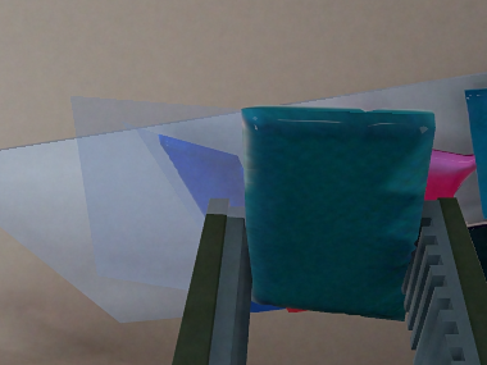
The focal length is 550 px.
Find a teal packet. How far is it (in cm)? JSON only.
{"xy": [330, 169], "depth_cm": 8.1}
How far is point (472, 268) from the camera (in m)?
0.09
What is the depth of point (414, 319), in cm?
10.3
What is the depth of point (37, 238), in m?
0.23
